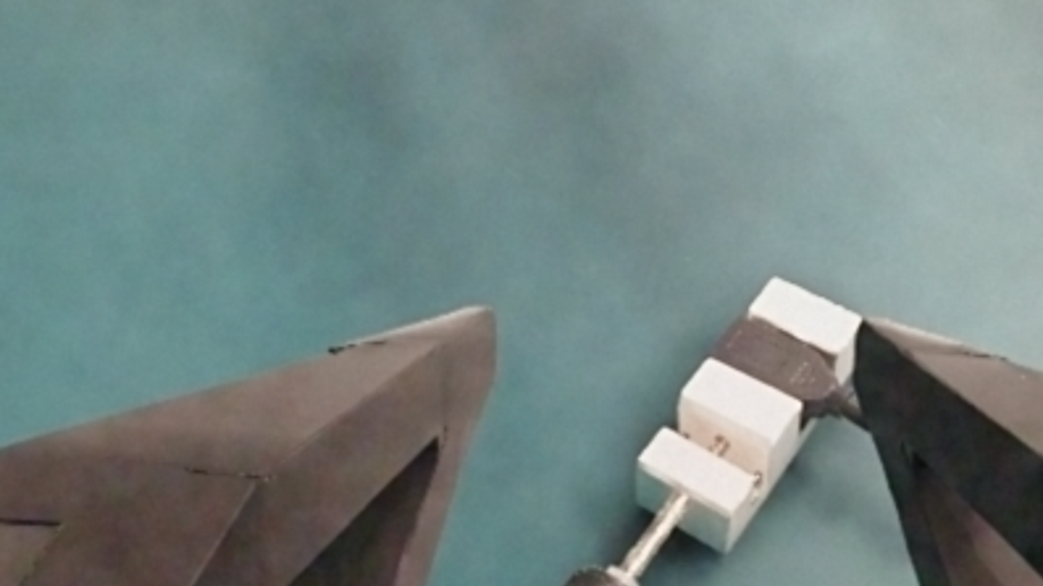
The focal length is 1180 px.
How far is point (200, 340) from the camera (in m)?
0.325
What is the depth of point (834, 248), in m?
0.342
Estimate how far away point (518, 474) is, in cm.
29.1
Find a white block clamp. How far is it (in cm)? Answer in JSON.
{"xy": [726, 434], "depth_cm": 27.4}
